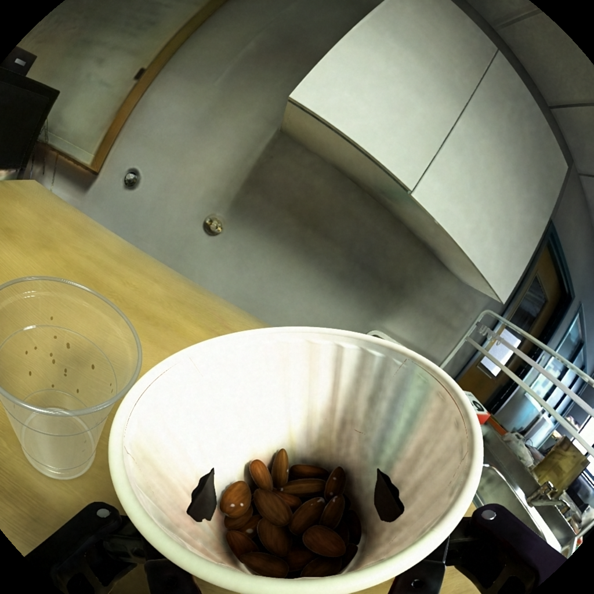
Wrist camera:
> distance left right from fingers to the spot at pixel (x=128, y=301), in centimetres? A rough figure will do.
Around 25cm to the left.
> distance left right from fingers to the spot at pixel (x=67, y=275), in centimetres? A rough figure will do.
Around 33cm to the left.
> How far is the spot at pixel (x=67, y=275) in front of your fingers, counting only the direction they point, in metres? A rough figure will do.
0.16m from the fingertips.
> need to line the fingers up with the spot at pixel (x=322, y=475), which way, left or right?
Right, that's it.
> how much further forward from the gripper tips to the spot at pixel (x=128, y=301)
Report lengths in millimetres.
Still 223mm.
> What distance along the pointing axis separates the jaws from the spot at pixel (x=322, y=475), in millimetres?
It's 8mm.
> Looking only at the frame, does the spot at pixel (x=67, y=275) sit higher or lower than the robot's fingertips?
The spot at pixel (x=67, y=275) is higher in the frame.
